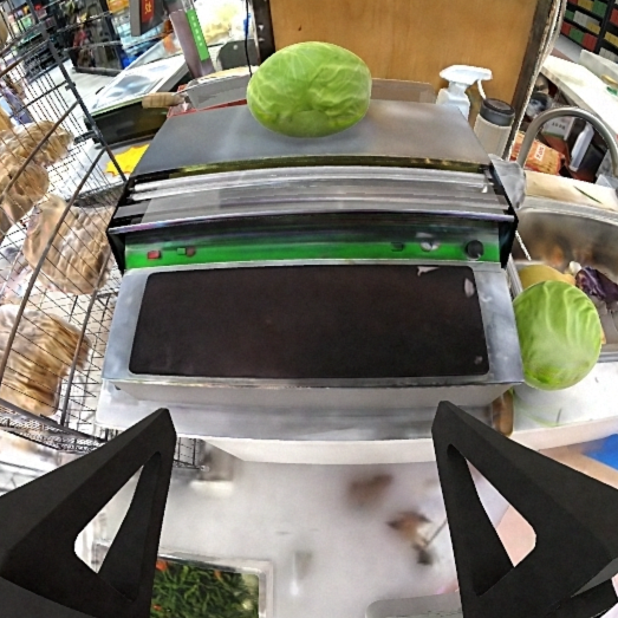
Aiming the tool tip at the green cabbage located at 284,97 without moving forward requires 1.0 inches left and 5.7 inches up.
The film wrap dispenser located at 372,254 has a depth from the camera of 15.4 inches.
With respect to the fingers, the film wrap dispenser located at 372,254 is located on the right.
The spot at 115,355 is positioned to the gripper's left.
The camera is separated from the green cabbage located at 284,97 by 13.2 inches.
